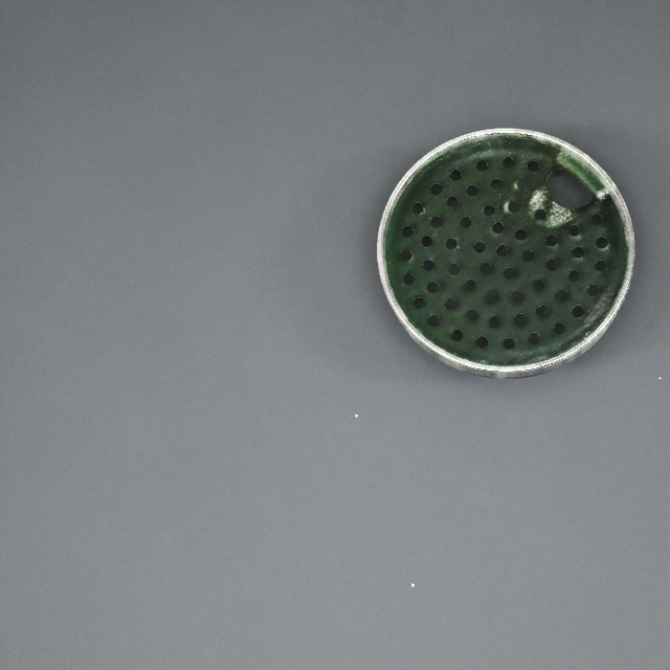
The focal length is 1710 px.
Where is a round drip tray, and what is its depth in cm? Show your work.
Position in the image: (527, 370)
Edges: (451, 140), (563, 365)
Size in pixels = √((563 − 451)² + (365 − 140)²) = 251 px
Physical size ≈ 9.2 cm
Depth = focal length × physical size ÷ size in pixels = 1710 × 9.2 ÷ 251 = 62.7 cm
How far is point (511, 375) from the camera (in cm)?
59.2
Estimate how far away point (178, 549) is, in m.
0.619
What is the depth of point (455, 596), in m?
0.606
